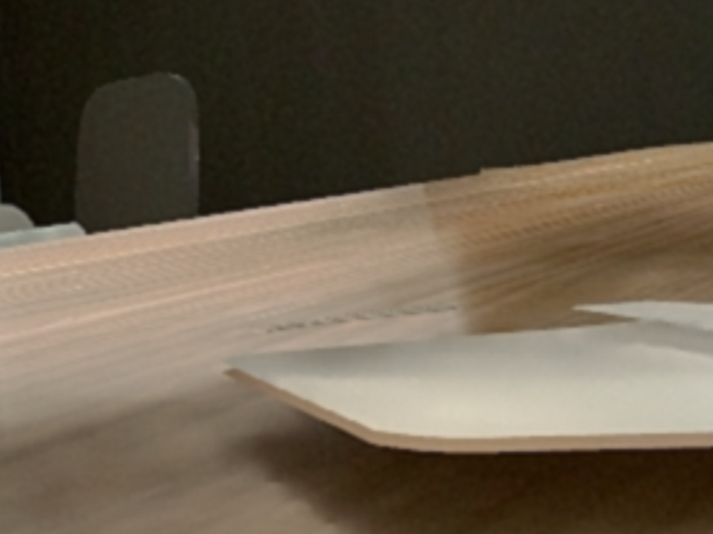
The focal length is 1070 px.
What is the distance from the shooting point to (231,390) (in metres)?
0.133

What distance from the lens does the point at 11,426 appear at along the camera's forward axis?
12.1 cm

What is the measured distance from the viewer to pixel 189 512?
0.290 feet

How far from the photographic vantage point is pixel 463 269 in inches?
9.38

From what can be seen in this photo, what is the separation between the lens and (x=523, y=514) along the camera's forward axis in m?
0.085

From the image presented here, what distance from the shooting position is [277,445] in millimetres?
107

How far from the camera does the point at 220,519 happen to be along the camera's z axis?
8.6 cm

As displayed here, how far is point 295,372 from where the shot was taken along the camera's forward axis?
0.104m

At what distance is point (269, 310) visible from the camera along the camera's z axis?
19.9 centimetres
